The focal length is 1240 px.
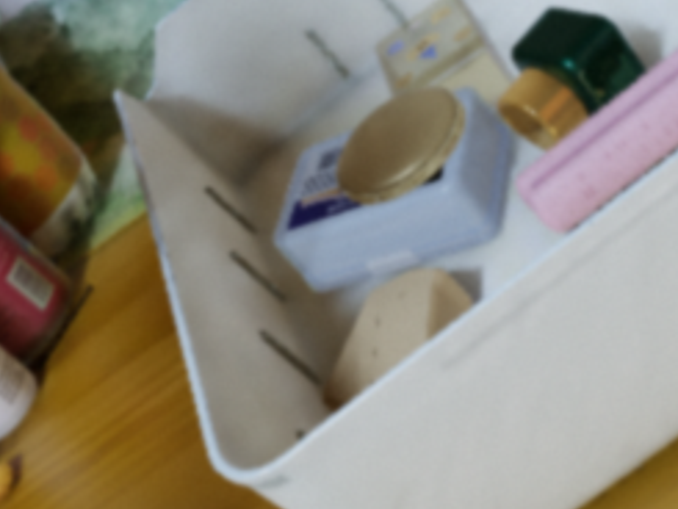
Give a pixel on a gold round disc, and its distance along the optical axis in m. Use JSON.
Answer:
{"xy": [372, 164], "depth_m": 0.472}

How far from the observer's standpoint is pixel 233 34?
0.60m

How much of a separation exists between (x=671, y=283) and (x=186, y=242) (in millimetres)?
200

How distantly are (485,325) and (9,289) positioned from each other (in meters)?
0.37

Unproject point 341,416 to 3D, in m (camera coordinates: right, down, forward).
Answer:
(0.001, 0.042, 0.327)

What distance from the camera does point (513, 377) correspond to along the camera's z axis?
1.111ft

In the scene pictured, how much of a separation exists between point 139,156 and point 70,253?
20.7 cm

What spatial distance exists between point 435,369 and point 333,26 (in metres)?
0.32

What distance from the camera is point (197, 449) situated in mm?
514

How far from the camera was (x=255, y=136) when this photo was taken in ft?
2.08

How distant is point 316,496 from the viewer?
342 millimetres

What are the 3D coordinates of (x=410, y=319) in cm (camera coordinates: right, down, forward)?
(2.5, 2.3, 44.2)

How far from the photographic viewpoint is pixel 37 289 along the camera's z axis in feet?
2.10

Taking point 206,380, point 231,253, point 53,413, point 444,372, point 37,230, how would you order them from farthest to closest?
1. point 37,230
2. point 53,413
3. point 231,253
4. point 206,380
5. point 444,372

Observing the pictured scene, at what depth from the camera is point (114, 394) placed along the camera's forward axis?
1.902ft

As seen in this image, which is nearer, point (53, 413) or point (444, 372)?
point (444, 372)

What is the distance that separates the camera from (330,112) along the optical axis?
2.050ft

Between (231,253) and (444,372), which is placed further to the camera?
(231,253)
